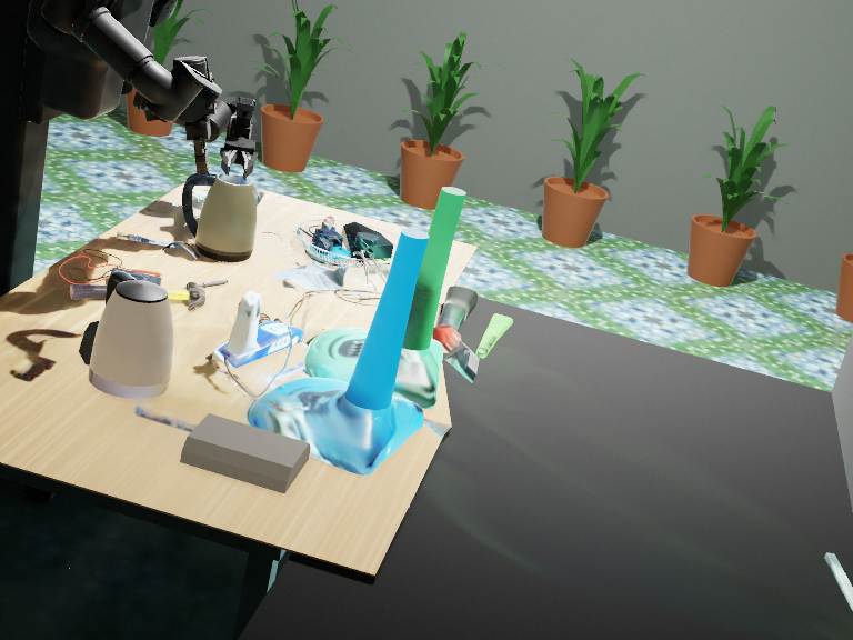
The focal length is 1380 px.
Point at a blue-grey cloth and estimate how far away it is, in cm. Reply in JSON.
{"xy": [321, 280], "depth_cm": 350.5}
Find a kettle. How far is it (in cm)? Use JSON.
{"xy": [111, 353], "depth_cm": 267.2}
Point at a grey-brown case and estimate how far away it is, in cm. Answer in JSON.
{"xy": [271, 461], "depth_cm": 249.3}
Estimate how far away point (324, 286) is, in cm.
348.7
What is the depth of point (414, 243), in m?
2.582
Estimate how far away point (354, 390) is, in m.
2.698
